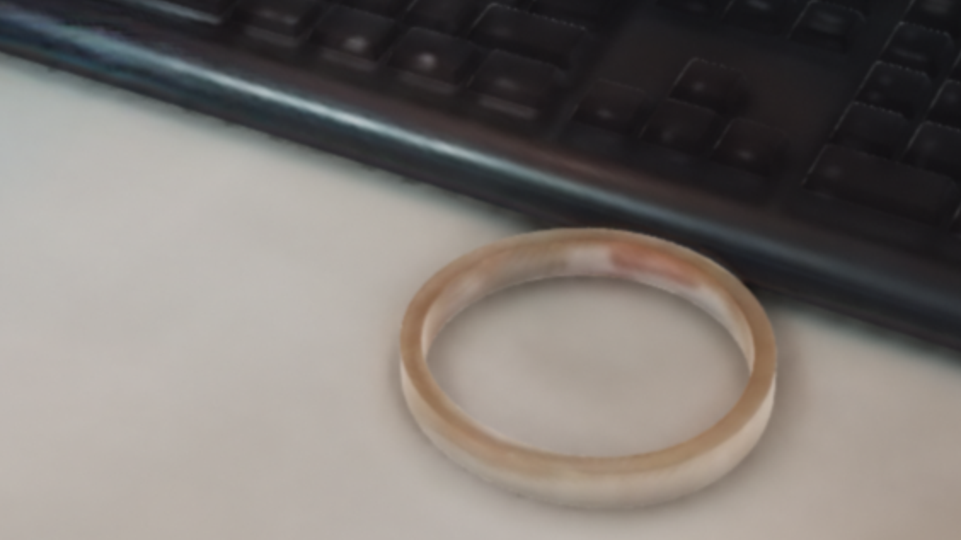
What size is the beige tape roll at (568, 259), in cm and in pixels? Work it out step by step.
Physical span ≈ 8.7 cm
Edges: (400, 367), (775, 367)
Span in the image = 775 - 400 = 375 px
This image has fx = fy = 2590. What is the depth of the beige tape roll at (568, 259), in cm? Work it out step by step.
Depth = focal length · physical span / span in the image = 2590 · 8.7 / 375 = 60.1 cm
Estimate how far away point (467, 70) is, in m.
0.69
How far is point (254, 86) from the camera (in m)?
0.69
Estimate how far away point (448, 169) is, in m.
0.66
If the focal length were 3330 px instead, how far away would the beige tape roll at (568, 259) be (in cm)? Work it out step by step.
Depth = focal length · physical span / span in the image = 3330 · 8.7 / 375 = 77.3 cm
